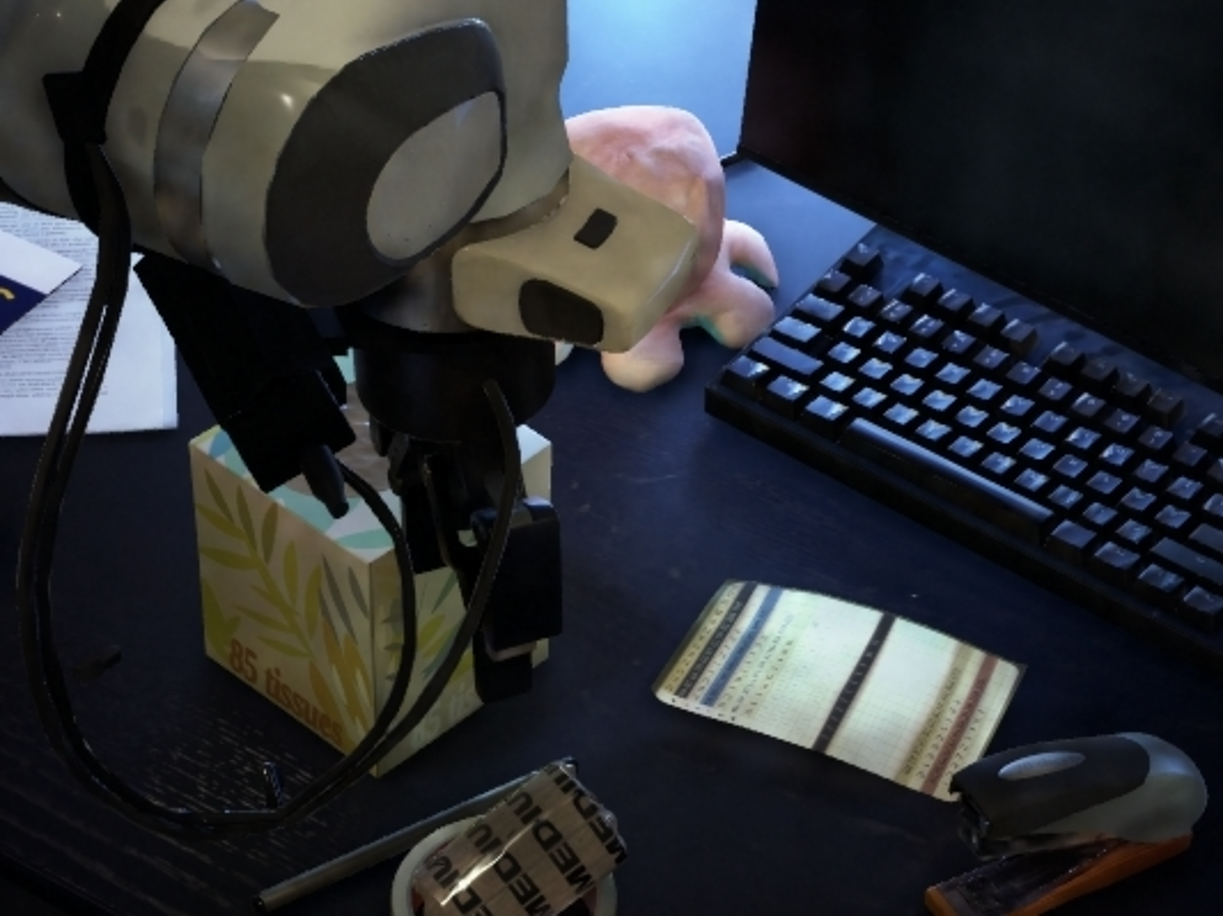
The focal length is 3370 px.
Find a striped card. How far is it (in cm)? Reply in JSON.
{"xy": [891, 708], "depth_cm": 152.9}
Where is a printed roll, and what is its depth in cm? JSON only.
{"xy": [563, 857], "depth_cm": 137.8}
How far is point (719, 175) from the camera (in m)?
1.690
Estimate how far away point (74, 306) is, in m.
1.728
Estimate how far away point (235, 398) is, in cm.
116.3
